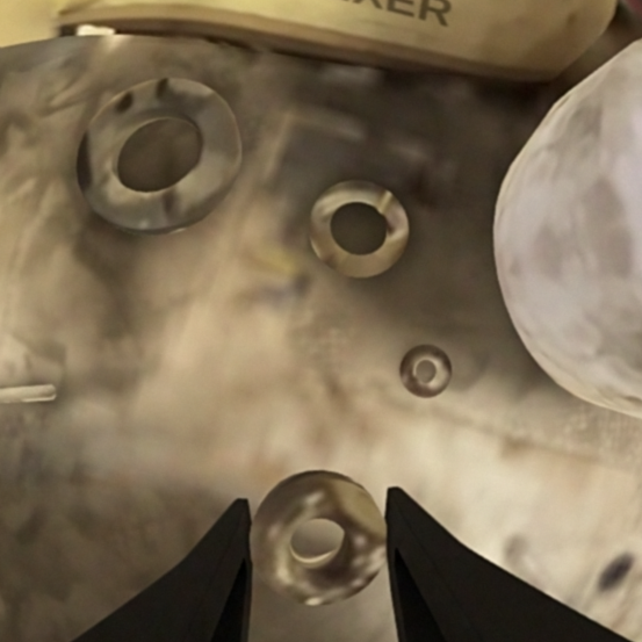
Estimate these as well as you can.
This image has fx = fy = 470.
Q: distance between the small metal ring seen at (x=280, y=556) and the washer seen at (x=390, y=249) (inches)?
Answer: 4.0
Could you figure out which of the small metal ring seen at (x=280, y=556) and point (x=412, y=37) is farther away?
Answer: point (x=412, y=37)
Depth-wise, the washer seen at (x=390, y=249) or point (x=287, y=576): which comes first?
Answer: point (x=287, y=576)
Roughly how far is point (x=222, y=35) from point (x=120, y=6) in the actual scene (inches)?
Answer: 1.6
